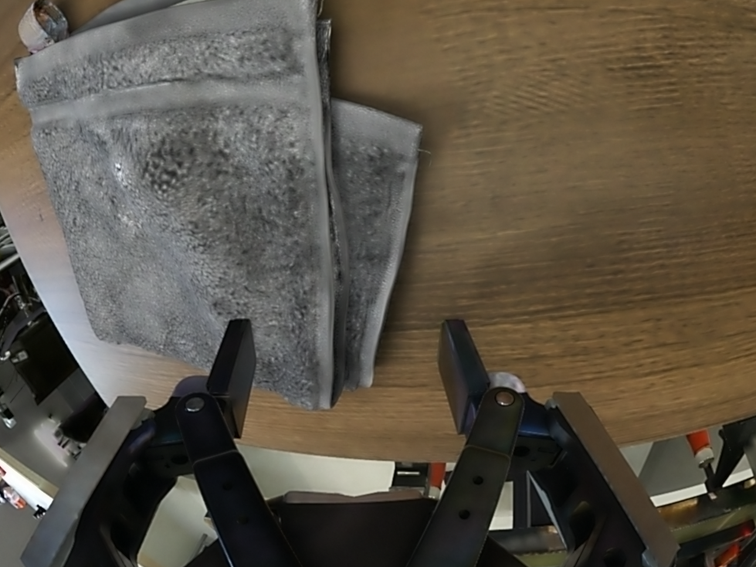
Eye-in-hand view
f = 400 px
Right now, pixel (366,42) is 0.104 m from the gripper tips.
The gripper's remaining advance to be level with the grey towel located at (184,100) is 0.019 m.
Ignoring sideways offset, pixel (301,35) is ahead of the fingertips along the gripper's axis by 0.012 m.
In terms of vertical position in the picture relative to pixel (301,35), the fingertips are further down.
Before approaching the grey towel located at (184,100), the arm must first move 0.058 m to the left and 0.083 m up.
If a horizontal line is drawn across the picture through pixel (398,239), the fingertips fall below it.
